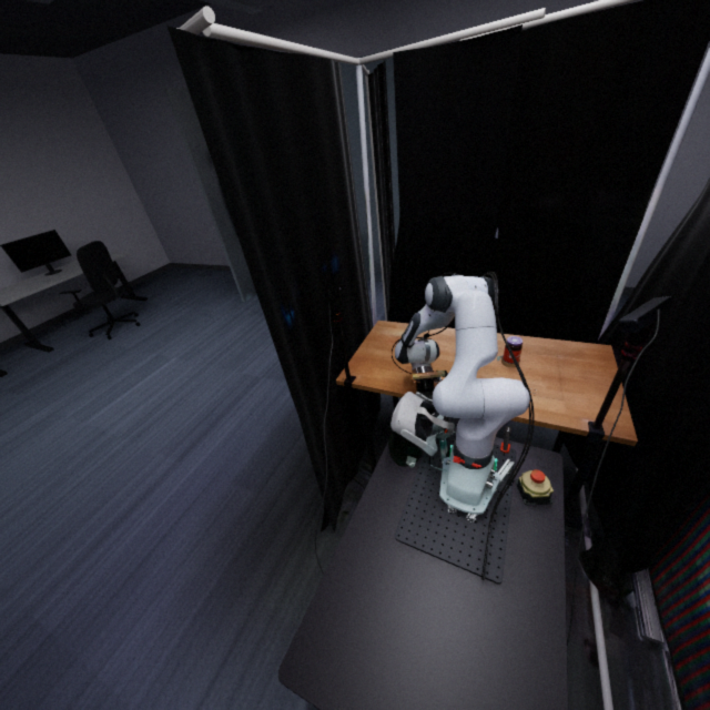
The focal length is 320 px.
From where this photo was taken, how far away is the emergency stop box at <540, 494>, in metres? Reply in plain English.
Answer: 0.99 meters from the camera.
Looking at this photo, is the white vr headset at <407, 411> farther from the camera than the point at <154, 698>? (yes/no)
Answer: no
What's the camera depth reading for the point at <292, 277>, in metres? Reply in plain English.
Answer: 1.23 meters.
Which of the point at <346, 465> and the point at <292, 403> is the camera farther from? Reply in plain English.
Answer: It would be the point at <292, 403>.
